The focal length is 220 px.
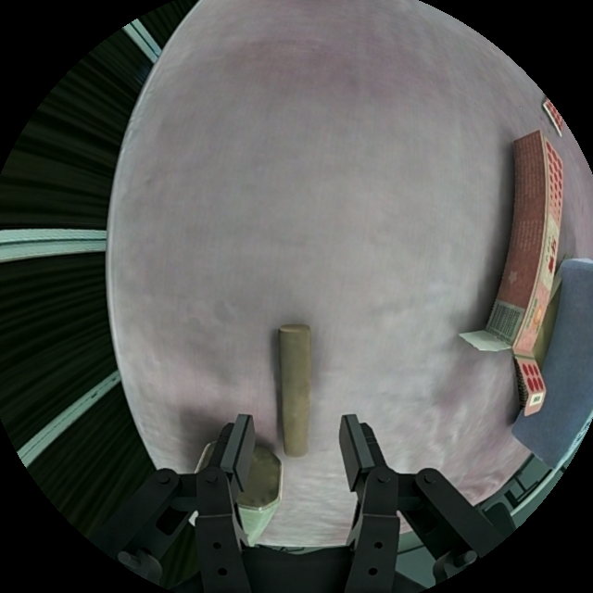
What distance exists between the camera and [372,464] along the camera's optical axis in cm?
6.6

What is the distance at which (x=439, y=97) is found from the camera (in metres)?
0.089

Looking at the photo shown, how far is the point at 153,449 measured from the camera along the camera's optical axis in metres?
0.151

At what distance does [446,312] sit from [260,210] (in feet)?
0.427

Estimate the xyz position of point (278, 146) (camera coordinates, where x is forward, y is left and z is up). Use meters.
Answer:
(0.102, 0.010, 0.082)

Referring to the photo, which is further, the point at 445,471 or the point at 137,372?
the point at 445,471

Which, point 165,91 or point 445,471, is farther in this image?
point 445,471

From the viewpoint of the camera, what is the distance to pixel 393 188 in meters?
0.107

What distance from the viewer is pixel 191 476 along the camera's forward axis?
60mm

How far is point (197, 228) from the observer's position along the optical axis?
11.1 centimetres

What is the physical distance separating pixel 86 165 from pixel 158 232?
0.546m

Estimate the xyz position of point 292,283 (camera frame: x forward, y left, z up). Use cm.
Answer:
(11.8, 0.2, 0.7)

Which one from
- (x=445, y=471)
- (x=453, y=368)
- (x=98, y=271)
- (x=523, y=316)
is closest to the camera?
(x=523, y=316)

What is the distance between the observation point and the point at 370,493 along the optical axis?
0.052 m

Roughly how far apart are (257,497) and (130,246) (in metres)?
0.178

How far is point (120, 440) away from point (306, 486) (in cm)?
68.0

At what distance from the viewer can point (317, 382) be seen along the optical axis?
0.428 feet
